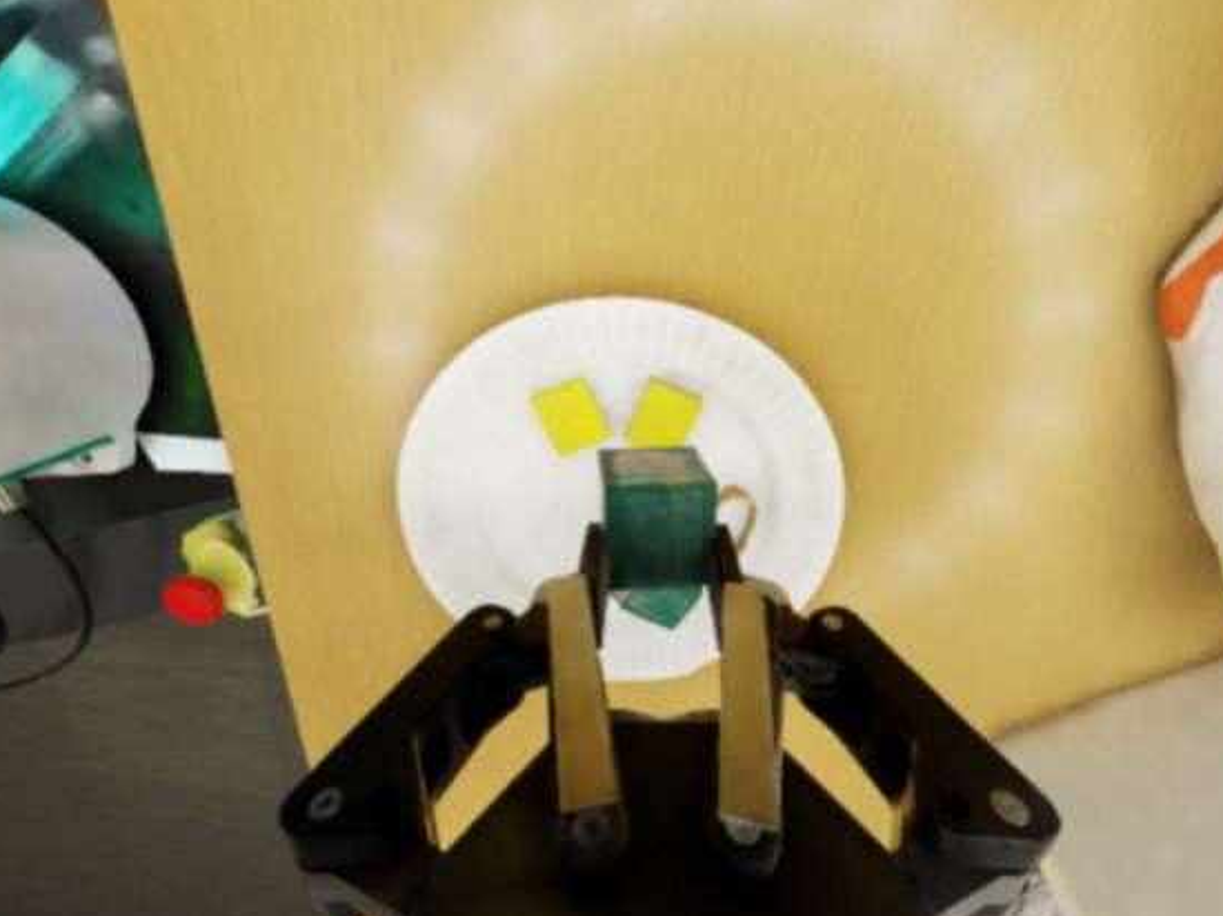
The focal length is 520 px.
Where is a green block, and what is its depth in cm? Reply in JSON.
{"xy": [665, 488], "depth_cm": 15.8}
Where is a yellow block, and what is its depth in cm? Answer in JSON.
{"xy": [568, 434], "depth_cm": 25.4}
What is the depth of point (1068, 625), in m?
0.317
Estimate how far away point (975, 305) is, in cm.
24.4
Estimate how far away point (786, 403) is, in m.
0.245
